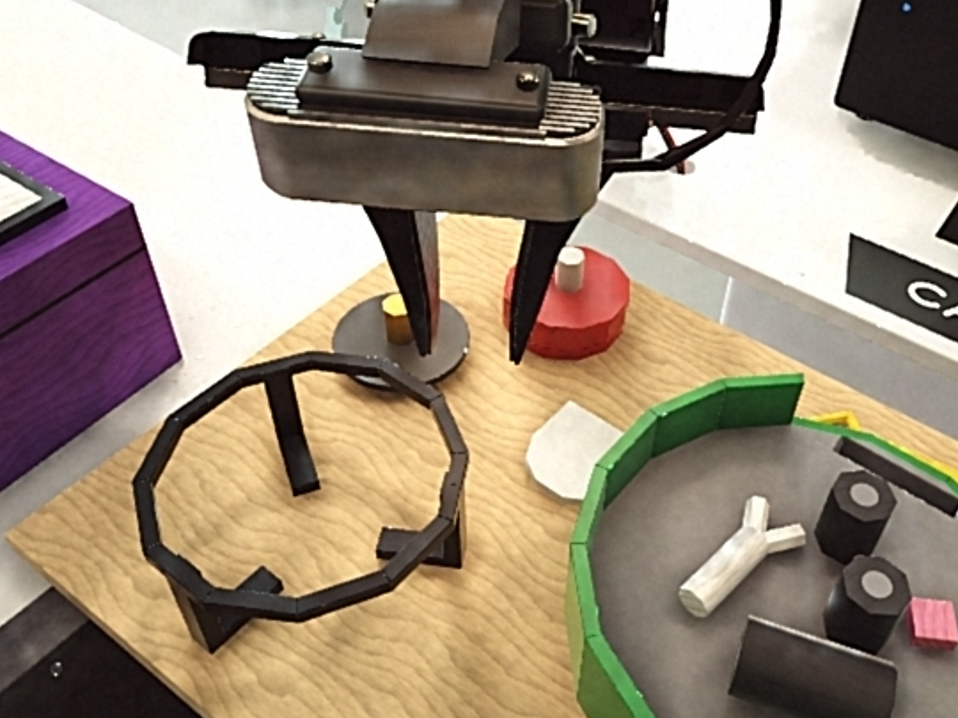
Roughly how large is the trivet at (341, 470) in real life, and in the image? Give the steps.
True span ≈ 11.2 cm
Endpoints: (140, 540), (459, 430)
Span in the image = √((459 - 140)² + (540 - 430)²) = 337 px
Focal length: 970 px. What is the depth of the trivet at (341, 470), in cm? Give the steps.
Distance = focal length × true span / span in the image = 970 × 11.2 / 337 = 32.2 cm
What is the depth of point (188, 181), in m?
0.556
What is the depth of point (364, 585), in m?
0.311
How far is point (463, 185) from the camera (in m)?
0.216
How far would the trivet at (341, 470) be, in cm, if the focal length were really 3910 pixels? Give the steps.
Distance = focal length × true span / span in the image = 3910 × 11.2 / 337 = 129.9 cm
